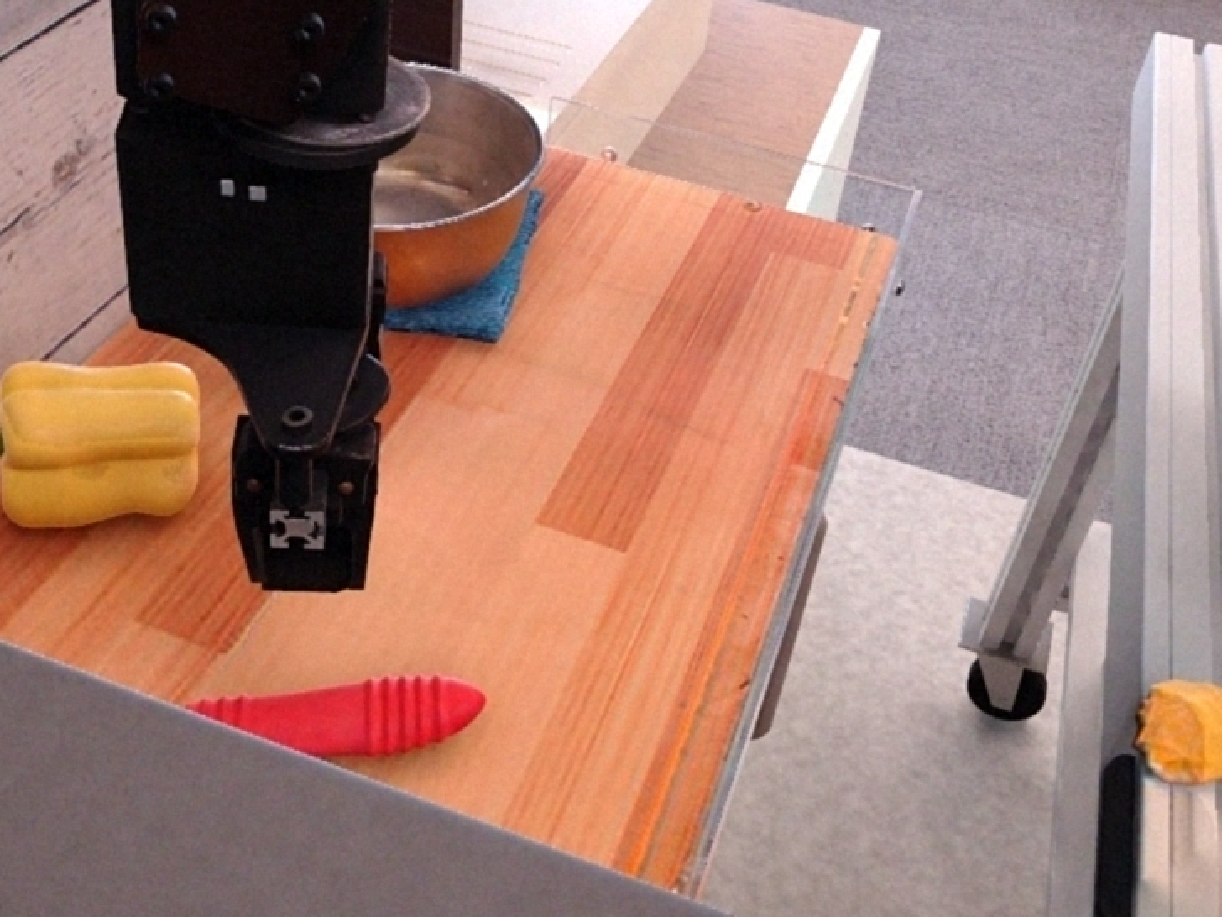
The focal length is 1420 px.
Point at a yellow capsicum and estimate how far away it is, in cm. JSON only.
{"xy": [135, 439], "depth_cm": 41.8}
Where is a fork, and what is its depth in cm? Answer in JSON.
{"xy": [343, 729], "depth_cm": 37.3}
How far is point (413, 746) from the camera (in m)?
0.37
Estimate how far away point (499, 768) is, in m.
0.38
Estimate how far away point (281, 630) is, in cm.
40.9
